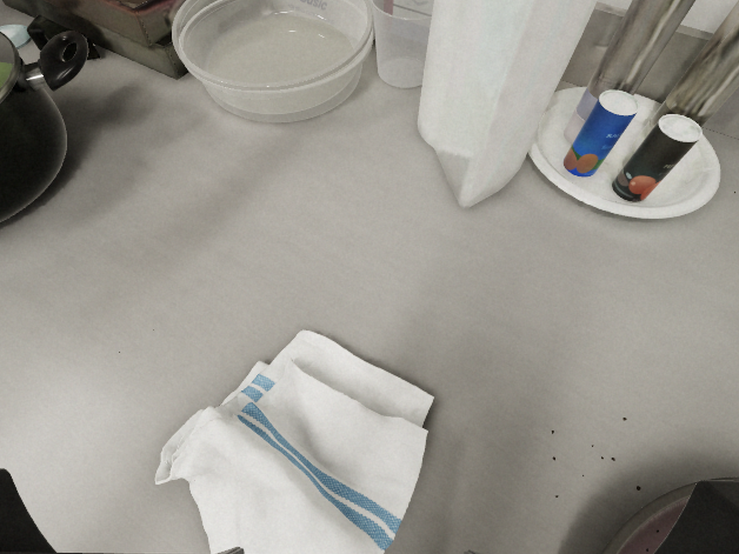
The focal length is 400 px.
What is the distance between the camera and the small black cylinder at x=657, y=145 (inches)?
The depth is 15.9 in.
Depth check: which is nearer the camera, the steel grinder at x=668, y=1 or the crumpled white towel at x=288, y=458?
The crumpled white towel, I think.
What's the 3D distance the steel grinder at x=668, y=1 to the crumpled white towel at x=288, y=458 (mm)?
500 mm
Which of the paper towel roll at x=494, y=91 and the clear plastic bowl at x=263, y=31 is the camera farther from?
It's the clear plastic bowl.
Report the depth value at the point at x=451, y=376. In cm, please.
Close to 36.1 cm.
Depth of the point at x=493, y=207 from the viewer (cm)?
It's roughly 46.0 cm from the lens.
